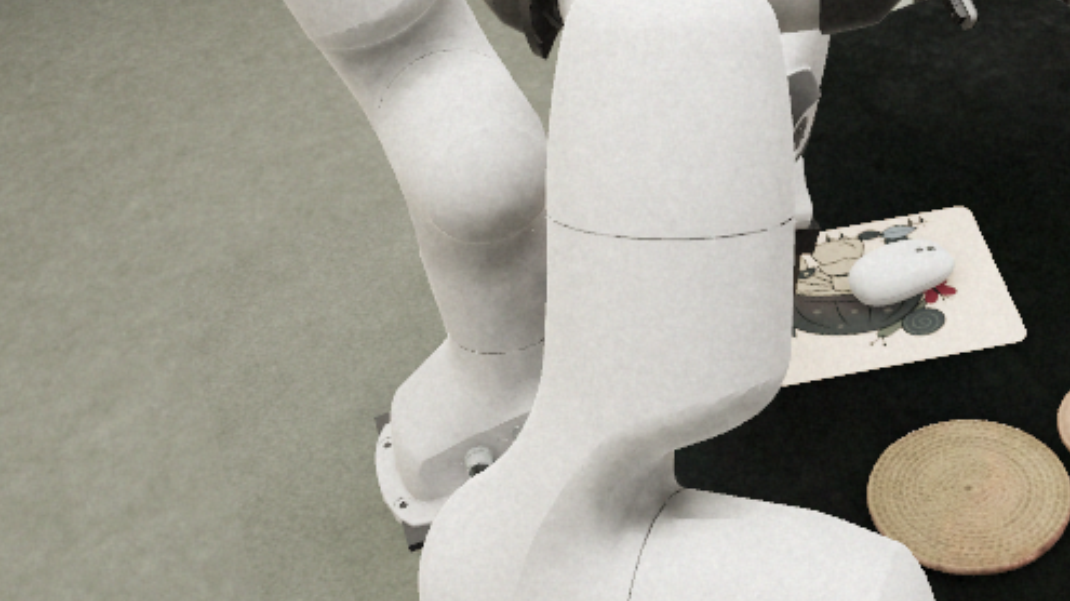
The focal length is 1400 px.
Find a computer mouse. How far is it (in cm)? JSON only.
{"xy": [893, 273], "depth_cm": 130.5}
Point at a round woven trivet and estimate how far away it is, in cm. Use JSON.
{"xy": [984, 528], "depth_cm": 108.7}
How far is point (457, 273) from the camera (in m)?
1.077
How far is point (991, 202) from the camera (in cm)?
141.6
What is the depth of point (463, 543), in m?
0.661
